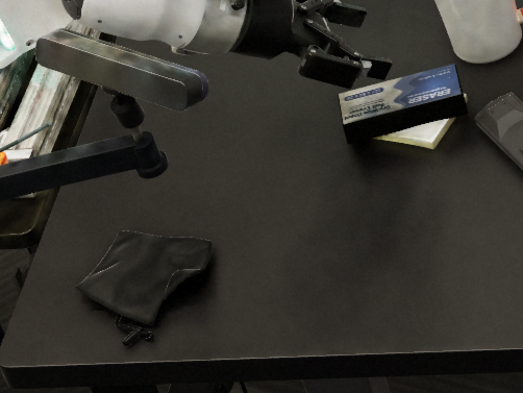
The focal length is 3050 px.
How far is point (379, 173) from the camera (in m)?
3.098
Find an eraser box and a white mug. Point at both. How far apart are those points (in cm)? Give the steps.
Eraser box: at (372, 108), depth ≈ 312.2 cm
White mug: at (478, 19), depth ≈ 314.7 cm
Gap in the image plane ≈ 14.4 cm
Depth gap = 314.7 - 312.2 = 2.5 cm
Total distance = √(gap in the image plane² + depth gap²) = √(14.4² + 2.5²) = 14.6 cm
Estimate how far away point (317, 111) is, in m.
3.204
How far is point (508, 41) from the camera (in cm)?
318.0
